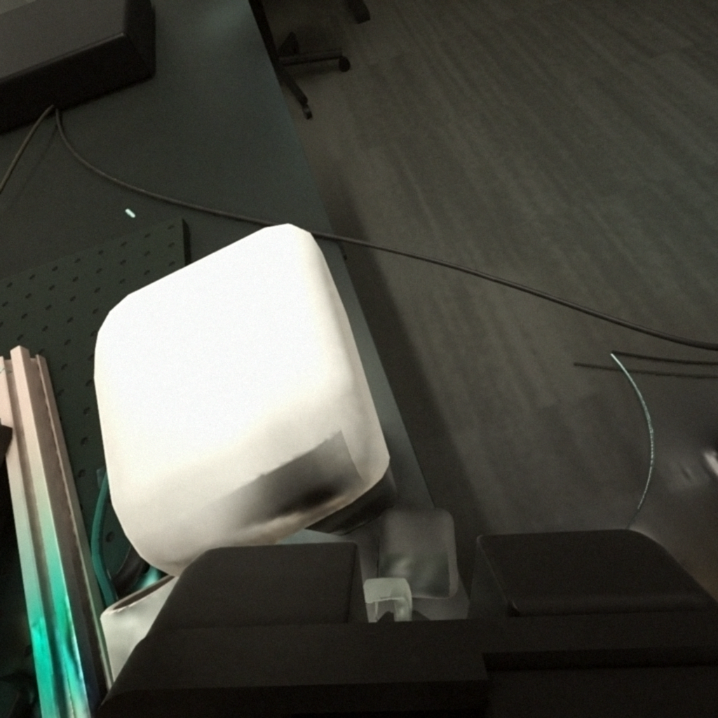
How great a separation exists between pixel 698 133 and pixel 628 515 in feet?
4.276

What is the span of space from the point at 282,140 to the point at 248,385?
45.0cm

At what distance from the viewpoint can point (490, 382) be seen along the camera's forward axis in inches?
41.31

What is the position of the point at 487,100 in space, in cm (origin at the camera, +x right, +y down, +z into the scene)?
(52.0, -104.4, 158.9)

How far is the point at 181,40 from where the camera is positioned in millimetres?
616

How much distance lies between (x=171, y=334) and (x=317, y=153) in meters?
1.772

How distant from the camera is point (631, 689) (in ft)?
0.096

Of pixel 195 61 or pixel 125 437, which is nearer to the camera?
pixel 125 437

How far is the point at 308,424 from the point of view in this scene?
77 millimetres

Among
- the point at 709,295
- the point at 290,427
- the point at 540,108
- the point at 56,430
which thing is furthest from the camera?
the point at 540,108

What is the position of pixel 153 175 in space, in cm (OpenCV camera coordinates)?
(-24.2, -21.6, 46.3)

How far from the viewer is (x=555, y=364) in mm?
1040

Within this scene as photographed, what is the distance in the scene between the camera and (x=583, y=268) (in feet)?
3.794

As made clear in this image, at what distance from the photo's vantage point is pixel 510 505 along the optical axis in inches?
35.68

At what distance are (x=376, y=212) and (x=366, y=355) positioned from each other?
1234 mm

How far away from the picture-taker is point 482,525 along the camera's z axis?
89.8cm

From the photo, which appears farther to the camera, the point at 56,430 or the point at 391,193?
the point at 391,193
